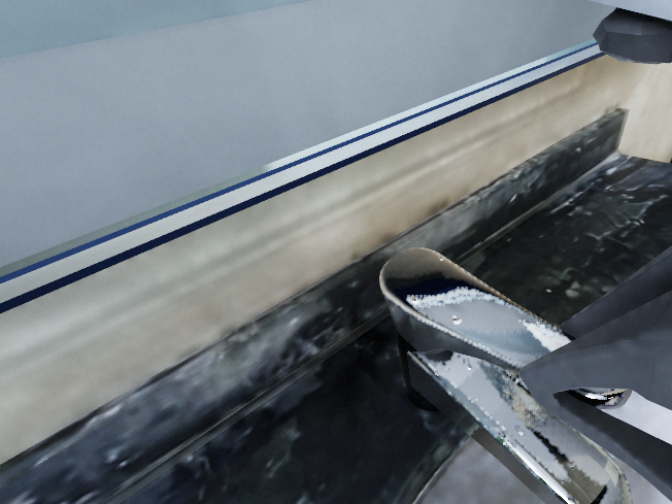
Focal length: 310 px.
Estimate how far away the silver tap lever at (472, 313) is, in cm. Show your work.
Physical size ≈ 4.0 cm
Endpoints: (449, 350), (489, 286)
Size in pixels = √((489 − 449)² + (350 − 286)²) = 75 px
Distance from the camera = focal length × physical size / size in pixels = 310 × 4.0 / 75 = 16.5 cm
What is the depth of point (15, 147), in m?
0.097
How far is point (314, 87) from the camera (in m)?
0.141
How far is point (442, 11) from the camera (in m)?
0.163
